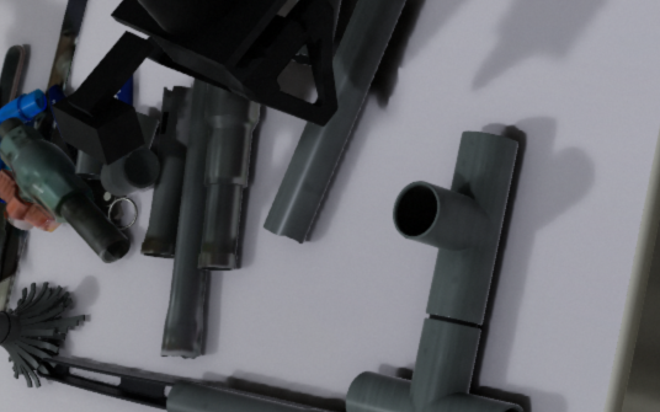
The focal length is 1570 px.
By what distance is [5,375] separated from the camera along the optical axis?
1.127m

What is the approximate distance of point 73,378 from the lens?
42.22 inches

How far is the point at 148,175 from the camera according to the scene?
1040 mm

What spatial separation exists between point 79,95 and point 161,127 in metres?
0.233

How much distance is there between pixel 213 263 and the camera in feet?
3.225

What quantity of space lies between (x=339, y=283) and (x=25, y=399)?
11.42 inches

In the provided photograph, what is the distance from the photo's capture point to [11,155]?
43.87 inches

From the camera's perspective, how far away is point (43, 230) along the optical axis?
1.093 m

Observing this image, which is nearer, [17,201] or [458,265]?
[458,265]

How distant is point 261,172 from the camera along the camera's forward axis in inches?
39.39

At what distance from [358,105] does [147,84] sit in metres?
0.206

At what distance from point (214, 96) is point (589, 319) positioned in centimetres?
30.0

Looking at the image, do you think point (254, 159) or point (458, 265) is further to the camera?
point (254, 159)

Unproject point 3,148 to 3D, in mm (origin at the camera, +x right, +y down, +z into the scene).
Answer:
(-232, -41, 1121)

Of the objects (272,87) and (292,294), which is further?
(292,294)

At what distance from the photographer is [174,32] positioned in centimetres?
81.5

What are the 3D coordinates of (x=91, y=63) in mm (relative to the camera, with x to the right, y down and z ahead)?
(-172, -103, 1135)
